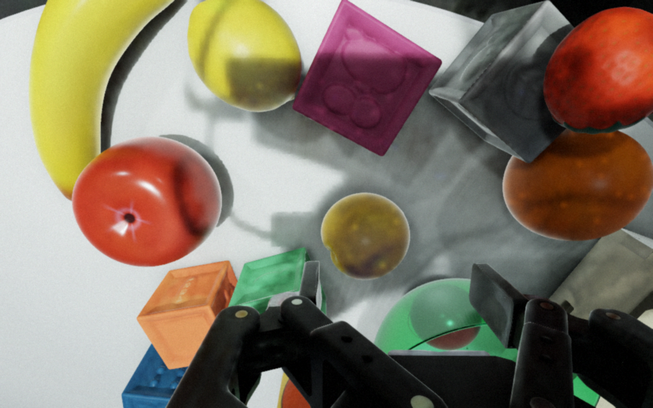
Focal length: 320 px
distance camera the small round fruit seen at column 361, row 232
(Unit: centimeters) A rough figure will do. Spell it out. Answer: Twenty centimetres
Work out how far the red toy apple seen at column 171, row 217 is from the camera's viewpoint. (Unit: centimeters) A rough figure will do. Spell it out. Answer: Seventeen centimetres
Please compare the yellow lemon seen at column 256, row 37 and the red rounded toy seen at column 601, row 97 and say which is nearer to the camera. Answer: The red rounded toy
